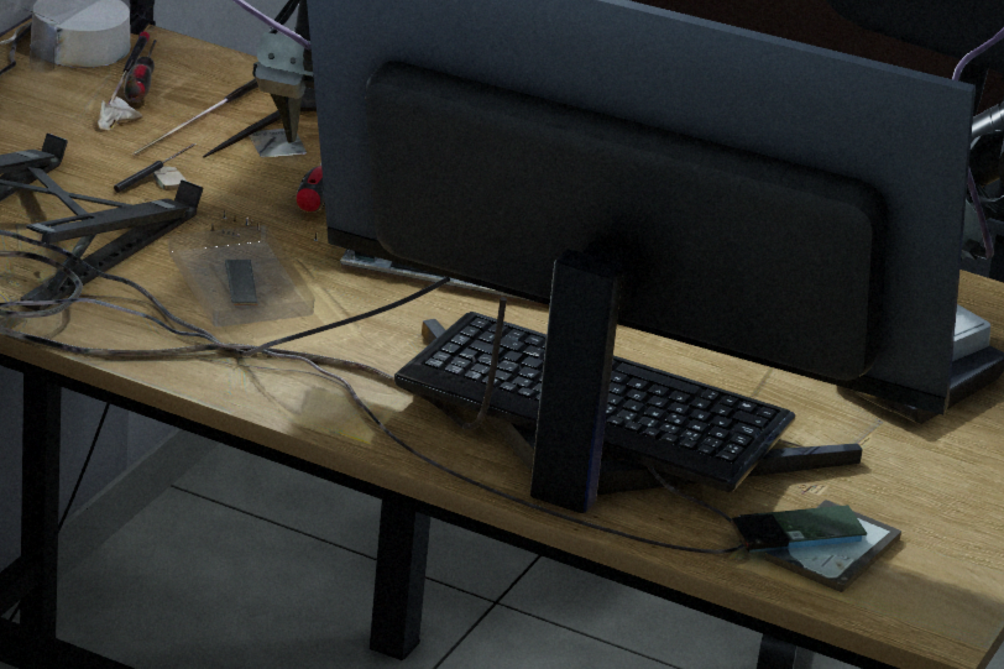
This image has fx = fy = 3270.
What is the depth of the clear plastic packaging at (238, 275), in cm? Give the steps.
True size ≈ 9.8 cm
Edge pixels: (186, 282), (296, 268)
Size in the image = √((296 − 186)² + (282 − 268)²) = 111 px
Distance = focal length × true size / size in the image = 3270 × 9.8 / 111 = 288.7 cm
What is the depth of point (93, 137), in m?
3.089
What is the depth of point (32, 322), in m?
2.784
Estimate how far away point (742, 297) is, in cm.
254.0
